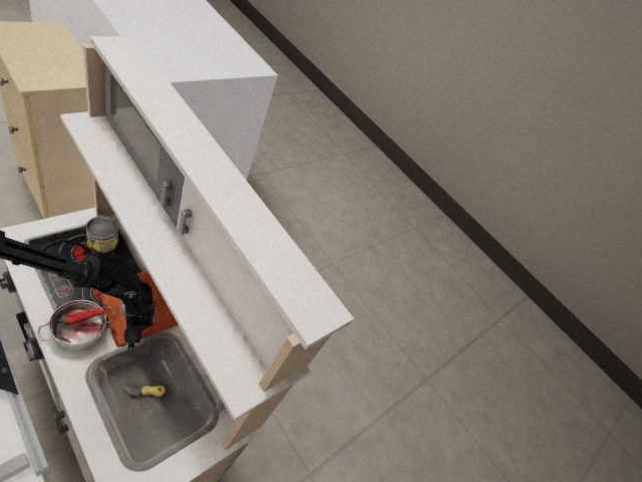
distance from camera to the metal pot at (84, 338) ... 0.8 m
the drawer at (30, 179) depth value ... 1.4 m
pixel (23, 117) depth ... 1.1 m
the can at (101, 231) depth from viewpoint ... 0.9 m
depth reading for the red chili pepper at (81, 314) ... 0.8 m
